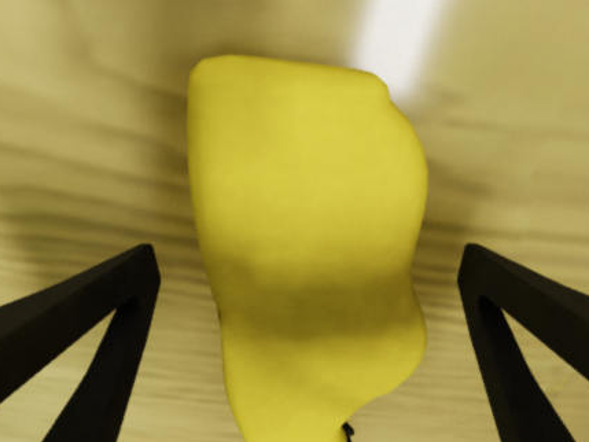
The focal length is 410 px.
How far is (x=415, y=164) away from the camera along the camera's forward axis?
0.286ft

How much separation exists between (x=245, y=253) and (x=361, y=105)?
0.041m

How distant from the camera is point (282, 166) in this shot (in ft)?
0.269

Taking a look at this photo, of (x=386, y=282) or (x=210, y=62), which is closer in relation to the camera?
(x=210, y=62)

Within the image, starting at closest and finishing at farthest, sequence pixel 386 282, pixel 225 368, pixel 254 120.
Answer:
pixel 254 120, pixel 386 282, pixel 225 368

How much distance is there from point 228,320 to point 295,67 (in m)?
0.075

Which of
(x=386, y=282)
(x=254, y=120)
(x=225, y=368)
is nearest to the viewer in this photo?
(x=254, y=120)

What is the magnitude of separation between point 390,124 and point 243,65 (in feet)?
0.104

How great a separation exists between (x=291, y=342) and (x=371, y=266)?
4.0cm

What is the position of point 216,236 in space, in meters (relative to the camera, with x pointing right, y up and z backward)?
(-0.017, -0.003, -0.092)

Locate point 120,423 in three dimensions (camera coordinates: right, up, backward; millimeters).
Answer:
(-41, -48, -101)

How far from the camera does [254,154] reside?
81mm

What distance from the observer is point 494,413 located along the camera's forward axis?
0.322 feet

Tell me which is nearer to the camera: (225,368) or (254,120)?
(254,120)

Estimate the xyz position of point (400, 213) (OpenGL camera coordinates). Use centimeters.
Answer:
(2.3, 0.2, -9.0)

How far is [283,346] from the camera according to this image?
12.3cm

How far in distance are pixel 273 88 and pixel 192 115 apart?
0.058ft

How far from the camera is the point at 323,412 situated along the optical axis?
0.450ft

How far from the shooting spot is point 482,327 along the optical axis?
4.04 inches

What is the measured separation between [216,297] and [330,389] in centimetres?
5.2

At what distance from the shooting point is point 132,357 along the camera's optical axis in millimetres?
105

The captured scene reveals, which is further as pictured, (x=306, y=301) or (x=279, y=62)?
(x=306, y=301)

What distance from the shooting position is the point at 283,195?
84 millimetres
